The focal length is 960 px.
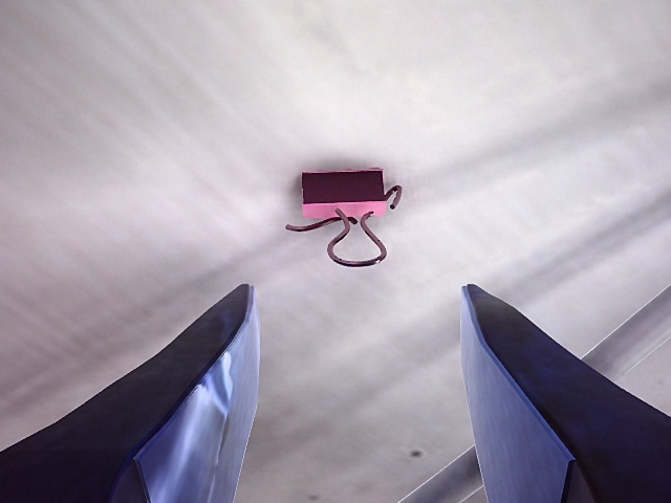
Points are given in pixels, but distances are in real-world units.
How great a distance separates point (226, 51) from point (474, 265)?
7.1cm

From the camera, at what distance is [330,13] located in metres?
0.154

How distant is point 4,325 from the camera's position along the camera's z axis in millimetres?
207

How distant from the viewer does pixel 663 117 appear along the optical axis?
172 millimetres

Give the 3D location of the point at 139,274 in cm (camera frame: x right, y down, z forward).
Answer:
(-4.0, 0.5, 19.7)

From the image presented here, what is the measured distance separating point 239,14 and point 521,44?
0.047 meters

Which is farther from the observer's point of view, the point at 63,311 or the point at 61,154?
the point at 63,311

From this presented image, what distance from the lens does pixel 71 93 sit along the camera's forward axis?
0.540 feet

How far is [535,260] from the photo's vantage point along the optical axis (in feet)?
0.648

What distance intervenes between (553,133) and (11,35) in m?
0.094

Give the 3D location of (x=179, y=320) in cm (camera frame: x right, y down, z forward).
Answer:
(-3.4, 1.5, 20.8)

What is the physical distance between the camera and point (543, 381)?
0.123 metres

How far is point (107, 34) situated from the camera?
6.15 inches

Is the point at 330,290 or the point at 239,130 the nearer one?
the point at 239,130

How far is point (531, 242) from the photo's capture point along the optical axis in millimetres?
194

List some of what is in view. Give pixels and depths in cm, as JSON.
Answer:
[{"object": "pink binder clip", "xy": [361, 188], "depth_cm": 17.4}]

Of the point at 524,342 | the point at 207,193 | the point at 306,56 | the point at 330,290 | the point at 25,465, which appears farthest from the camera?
the point at 330,290
